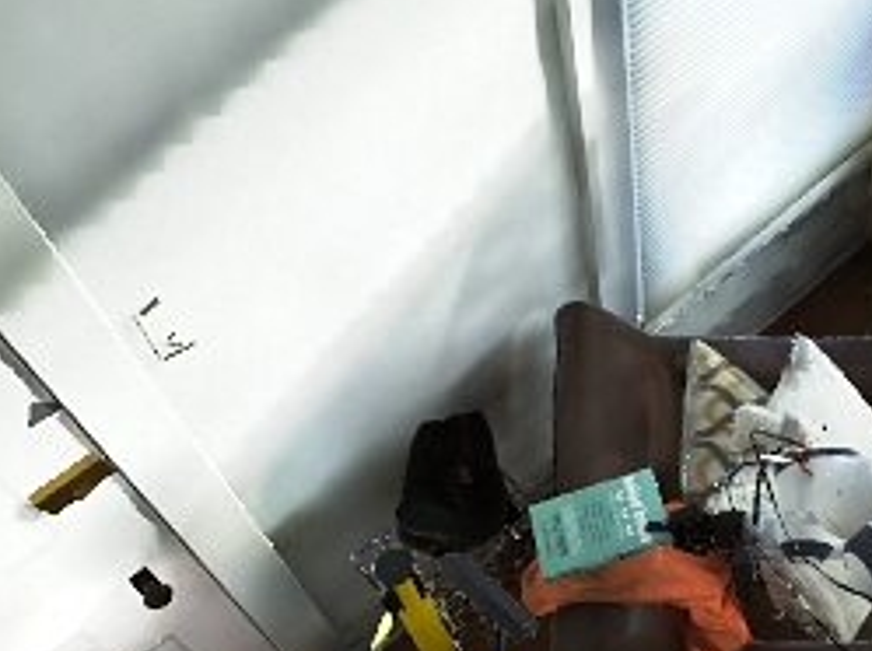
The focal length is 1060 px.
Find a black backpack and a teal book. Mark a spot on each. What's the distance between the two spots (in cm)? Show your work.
Black backpack: pixel (453, 474), depth ≈ 215.4 cm
Teal book: pixel (583, 519), depth ≈ 190.5 cm
Offset in the image plane ≈ 27.4 cm
Depth offset = 215.4 − 190.5 = 24.9 cm
Distance = √(offset in the image plane² + depth offset²) = √(27.4² + 24.9²) = 37.0 cm
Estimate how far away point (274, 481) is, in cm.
211.2
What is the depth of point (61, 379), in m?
1.578
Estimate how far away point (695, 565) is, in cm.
201.4
